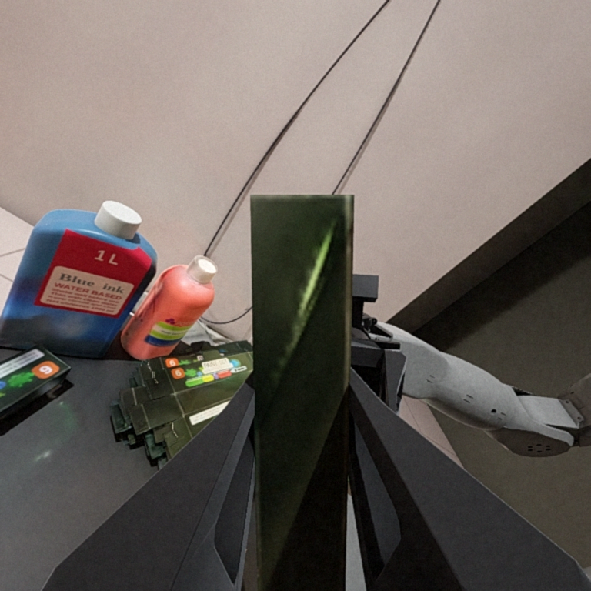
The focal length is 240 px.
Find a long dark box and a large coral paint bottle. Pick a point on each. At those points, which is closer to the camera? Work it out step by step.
Long dark box: pixel (308, 285), depth ≈ 8.1 cm
Large coral paint bottle: pixel (145, 340), depth ≈ 33.7 cm
Depths: 8.1 < 33.7
Closer: long dark box
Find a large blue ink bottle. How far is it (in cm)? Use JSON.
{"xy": [68, 300], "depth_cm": 25.4}
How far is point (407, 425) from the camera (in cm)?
6.2
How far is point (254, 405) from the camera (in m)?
0.084
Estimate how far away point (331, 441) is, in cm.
8.7
